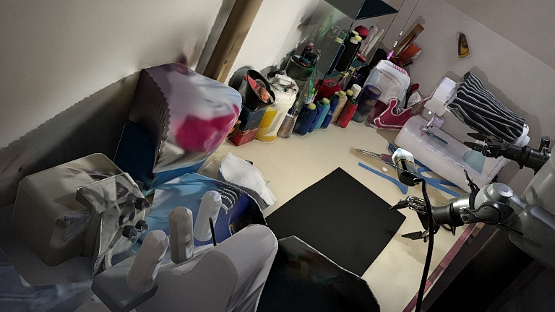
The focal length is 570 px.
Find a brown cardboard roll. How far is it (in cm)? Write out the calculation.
Position in the image: (227, 44)
Edge pixels: (221, 32), (243, 42)
Apparent size = √((243 − 221)² + (42 − 32)²) = 24 px
Physical size ≈ 5.7 cm
Depth = focal length × physical size / apparent size = 570 × 5.7 / 24 = 135.4 cm
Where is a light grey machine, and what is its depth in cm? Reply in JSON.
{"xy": [192, 274], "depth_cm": 95.4}
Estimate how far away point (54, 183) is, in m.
1.10
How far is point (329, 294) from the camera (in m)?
1.29
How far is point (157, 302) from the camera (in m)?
1.03
